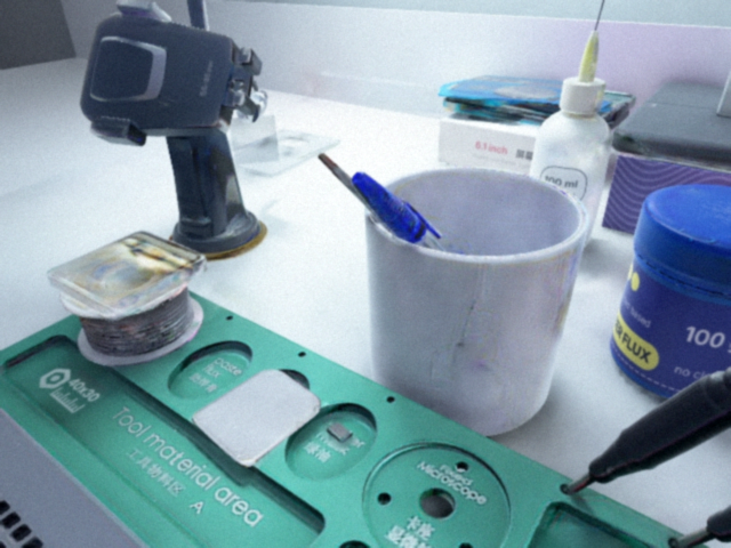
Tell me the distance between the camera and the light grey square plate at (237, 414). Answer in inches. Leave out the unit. 7.9
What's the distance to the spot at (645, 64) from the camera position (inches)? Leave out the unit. 18.4
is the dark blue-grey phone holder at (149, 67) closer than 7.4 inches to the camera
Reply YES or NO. NO.
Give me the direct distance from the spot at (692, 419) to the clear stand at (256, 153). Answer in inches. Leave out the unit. 16.6
